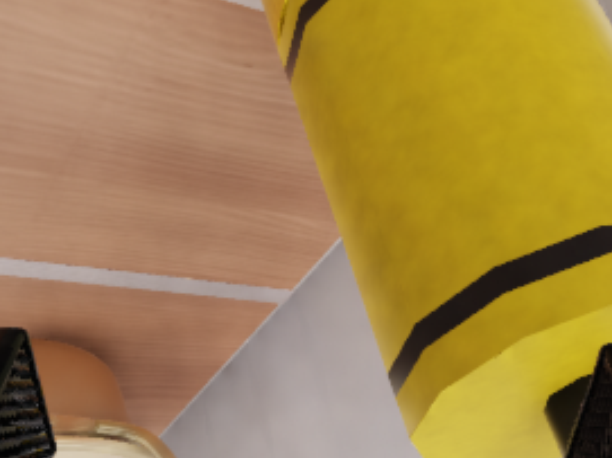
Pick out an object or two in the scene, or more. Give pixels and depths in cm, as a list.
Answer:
- yellow cylinder (464, 16): 21.7 cm

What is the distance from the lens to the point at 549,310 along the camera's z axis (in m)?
0.18

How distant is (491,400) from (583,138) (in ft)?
0.18

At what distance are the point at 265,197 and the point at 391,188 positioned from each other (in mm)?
210

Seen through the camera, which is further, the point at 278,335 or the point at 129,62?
the point at 278,335

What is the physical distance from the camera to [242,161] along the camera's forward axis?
0.39 meters

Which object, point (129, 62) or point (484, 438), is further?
point (129, 62)

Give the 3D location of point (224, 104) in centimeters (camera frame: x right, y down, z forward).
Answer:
(-3.0, -4.6, 36.4)

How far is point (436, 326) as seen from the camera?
191mm

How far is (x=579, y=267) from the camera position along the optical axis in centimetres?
18.0

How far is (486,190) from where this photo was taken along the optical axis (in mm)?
194

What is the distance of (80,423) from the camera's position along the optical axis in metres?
0.43

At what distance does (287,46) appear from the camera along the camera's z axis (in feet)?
0.85

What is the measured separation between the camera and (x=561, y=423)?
0.652 ft

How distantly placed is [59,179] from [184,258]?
8.1 cm

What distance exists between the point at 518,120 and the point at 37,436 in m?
0.12

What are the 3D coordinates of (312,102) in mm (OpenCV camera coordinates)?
(2, -31, 244)

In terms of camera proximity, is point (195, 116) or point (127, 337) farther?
point (127, 337)
